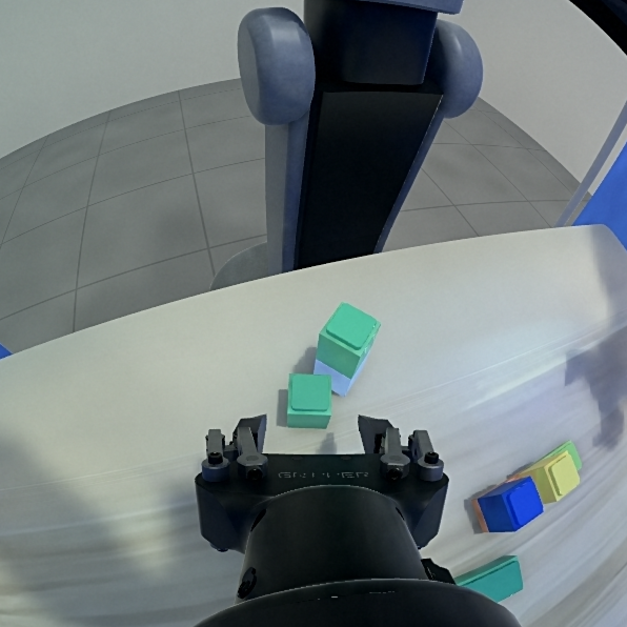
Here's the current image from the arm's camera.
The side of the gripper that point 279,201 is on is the left.
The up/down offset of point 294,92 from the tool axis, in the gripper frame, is 28 centimeters up.
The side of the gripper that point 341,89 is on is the right.
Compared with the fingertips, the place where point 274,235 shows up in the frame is higher.
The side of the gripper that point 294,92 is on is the left.
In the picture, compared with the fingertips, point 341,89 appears higher.
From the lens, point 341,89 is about 28 centimeters away.
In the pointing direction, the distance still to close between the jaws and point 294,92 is 7 centimeters.
